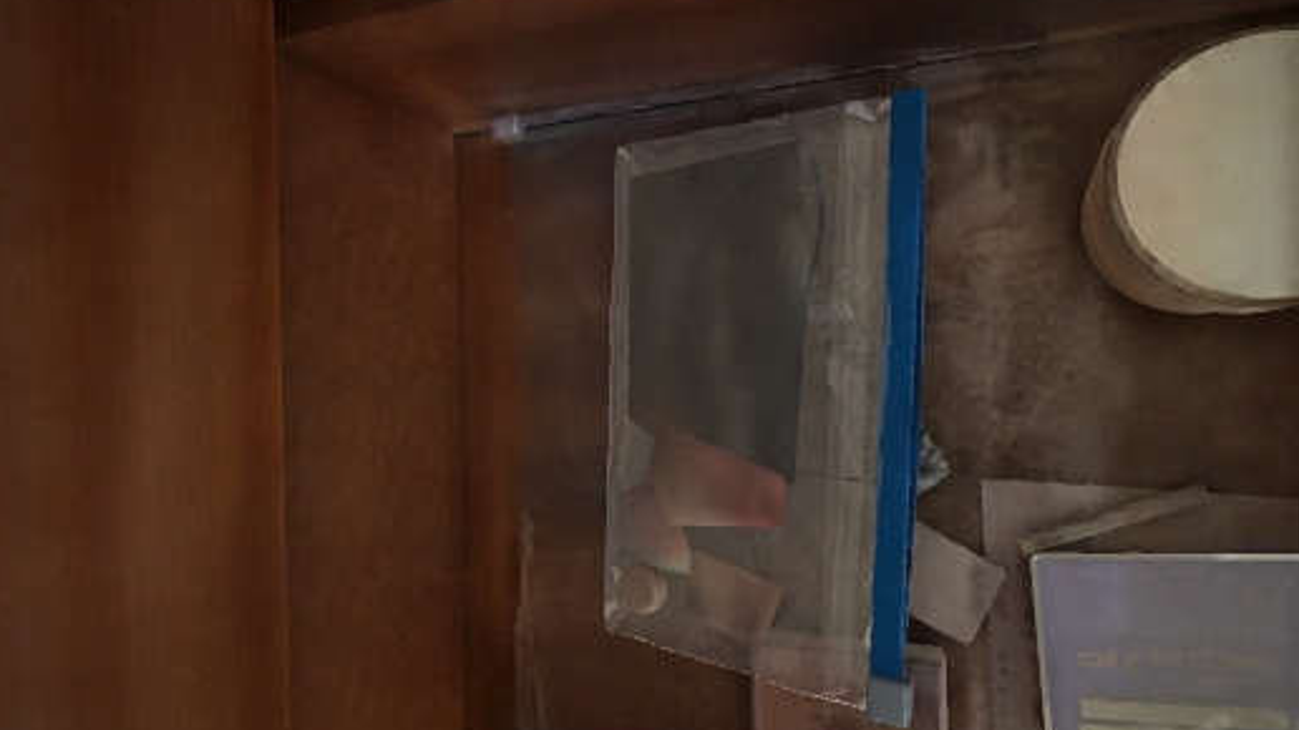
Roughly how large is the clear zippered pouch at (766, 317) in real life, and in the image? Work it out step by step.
Real size ≈ 19.0 cm
Endpoints: (759, 676), (770, 118)
Size in the image = √((770 − 759)² + (676 − 118)²) = 558 px
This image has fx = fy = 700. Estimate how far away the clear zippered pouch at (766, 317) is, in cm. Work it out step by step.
Depth = focal length × real size / size in the image = 700 × 19.0 / 558 = 23.8 cm
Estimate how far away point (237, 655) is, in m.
0.175
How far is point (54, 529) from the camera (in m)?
0.139
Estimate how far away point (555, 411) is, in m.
0.300
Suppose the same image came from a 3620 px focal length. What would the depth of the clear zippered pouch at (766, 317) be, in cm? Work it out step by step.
Depth = focal length × real size / size in the image = 3620 × 19.0 / 558 = 123.3 cm
